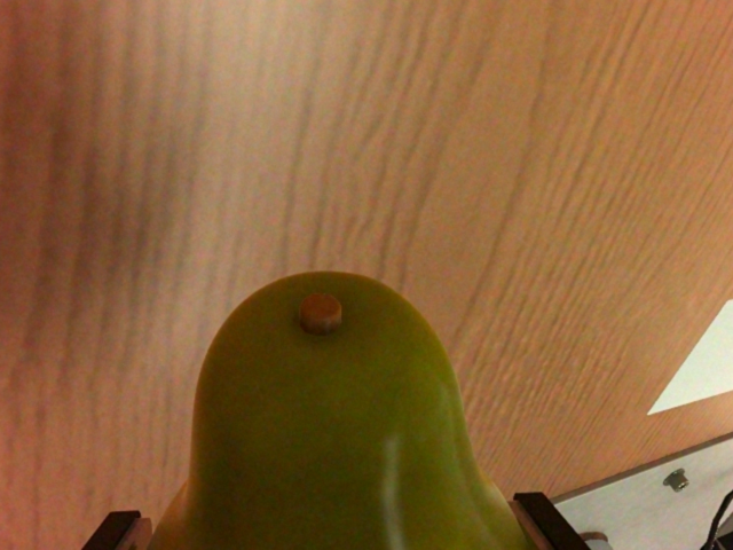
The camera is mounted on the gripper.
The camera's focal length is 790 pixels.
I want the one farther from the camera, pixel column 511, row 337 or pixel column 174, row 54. That's pixel column 511, row 337.
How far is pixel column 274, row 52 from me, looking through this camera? 6.3 inches or so.
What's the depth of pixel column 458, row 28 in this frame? 7.0 inches from the camera.
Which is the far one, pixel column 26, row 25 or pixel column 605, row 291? Pixel column 605, row 291, by depth.
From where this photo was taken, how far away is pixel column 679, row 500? Its depth is about 19.5 inches.
